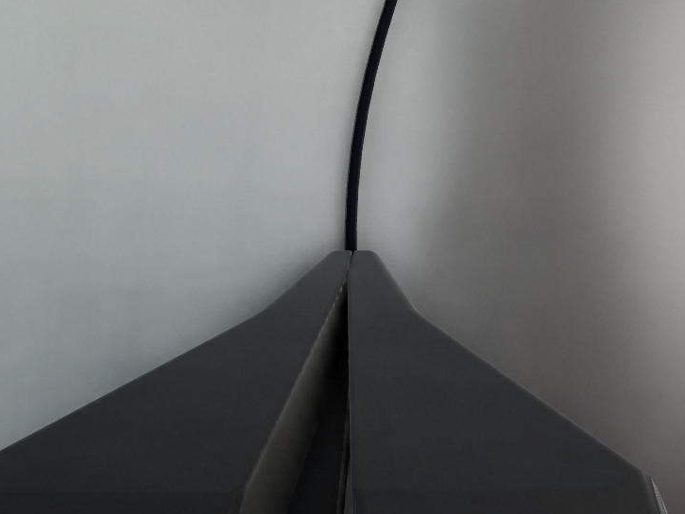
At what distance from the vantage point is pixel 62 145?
140 millimetres

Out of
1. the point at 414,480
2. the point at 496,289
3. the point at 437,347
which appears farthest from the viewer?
the point at 496,289

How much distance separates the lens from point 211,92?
13.9 cm

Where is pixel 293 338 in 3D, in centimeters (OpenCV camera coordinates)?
(-0.5, 0.8, 8.6)

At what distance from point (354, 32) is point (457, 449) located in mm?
91

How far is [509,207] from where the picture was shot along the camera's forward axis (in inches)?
5.32

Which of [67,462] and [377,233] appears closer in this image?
[67,462]

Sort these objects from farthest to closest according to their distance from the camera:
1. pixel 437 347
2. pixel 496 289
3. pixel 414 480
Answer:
pixel 496 289 > pixel 437 347 > pixel 414 480

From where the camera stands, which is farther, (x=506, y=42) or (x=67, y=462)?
(x=506, y=42)

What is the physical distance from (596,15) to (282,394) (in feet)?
0.302

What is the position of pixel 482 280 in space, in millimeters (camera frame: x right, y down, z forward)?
(21, 3, 135)

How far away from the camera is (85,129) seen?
0.140 m

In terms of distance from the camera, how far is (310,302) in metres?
0.099

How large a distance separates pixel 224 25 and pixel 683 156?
0.073 m

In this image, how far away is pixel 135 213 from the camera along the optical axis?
0.454 ft

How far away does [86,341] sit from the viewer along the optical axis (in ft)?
0.451

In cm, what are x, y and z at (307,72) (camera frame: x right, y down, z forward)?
(-0.5, -2.8, 13.9)

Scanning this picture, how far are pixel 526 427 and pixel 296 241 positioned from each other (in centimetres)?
7.7

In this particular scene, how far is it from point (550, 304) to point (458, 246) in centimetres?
1.6

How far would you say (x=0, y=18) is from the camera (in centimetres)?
14.2

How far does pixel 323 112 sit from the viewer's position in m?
0.138

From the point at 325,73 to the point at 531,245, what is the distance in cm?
4.1

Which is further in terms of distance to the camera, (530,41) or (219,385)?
(530,41)
